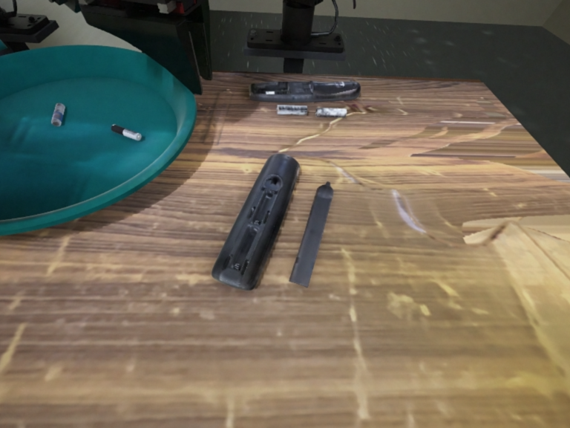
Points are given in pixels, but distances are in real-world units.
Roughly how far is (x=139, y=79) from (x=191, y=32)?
18.2 centimetres

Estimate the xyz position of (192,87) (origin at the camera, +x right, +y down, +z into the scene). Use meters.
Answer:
(-0.113, -0.155, 0.297)

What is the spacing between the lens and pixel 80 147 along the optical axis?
1.068 feet

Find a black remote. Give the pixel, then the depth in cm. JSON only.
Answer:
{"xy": [247, 267], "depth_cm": 23.6}

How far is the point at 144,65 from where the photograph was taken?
0.39 meters

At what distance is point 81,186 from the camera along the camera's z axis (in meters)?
0.29

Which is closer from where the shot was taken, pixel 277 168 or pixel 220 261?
pixel 220 261

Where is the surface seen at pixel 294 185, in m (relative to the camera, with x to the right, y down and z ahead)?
(0.012, -0.037, 0.314)

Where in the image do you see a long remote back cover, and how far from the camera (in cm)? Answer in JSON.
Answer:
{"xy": [297, 271], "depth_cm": 25.7}

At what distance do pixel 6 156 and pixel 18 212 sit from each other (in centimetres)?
10.2

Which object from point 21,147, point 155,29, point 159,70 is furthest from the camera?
point 159,70

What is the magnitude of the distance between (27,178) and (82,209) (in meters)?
0.13

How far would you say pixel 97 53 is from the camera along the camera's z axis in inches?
15.45

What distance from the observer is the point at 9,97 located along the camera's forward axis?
14.29 inches

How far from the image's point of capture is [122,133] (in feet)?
1.09

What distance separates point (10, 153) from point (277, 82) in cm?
40.0

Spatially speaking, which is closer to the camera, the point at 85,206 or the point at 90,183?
the point at 85,206

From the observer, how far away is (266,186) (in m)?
0.30

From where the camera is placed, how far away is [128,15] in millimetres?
231
